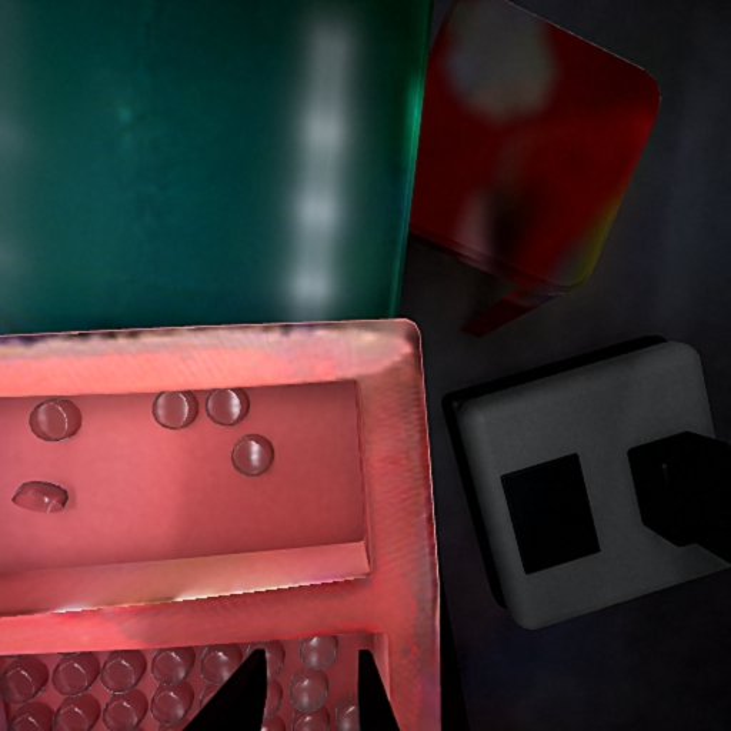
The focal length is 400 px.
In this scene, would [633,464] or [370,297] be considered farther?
[633,464]

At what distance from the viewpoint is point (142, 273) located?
0.460 feet

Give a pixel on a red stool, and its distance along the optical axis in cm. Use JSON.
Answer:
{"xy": [520, 183], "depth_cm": 47.2}

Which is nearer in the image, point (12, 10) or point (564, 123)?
point (12, 10)

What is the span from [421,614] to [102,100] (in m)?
0.20

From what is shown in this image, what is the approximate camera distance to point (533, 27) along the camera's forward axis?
457mm

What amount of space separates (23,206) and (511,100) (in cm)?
49.9

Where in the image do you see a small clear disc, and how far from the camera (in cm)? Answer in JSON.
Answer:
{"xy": [253, 459], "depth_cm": 13.7}

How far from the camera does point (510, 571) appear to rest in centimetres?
76.9

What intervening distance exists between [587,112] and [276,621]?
0.58 m

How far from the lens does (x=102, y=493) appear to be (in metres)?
0.14

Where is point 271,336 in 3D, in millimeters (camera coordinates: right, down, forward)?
(-27, -8, 117)

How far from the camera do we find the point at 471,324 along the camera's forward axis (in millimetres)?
830

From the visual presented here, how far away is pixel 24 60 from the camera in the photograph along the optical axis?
132 mm

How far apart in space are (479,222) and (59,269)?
0.43 meters

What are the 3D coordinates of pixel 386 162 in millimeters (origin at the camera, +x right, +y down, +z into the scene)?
(7, -72, 142)

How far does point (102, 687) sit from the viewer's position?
0.481 feet

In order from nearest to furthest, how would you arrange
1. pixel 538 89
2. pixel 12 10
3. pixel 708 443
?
1. pixel 12 10
2. pixel 538 89
3. pixel 708 443

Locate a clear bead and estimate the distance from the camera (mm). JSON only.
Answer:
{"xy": [226, 400], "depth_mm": 134}

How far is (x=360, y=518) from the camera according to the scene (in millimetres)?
147
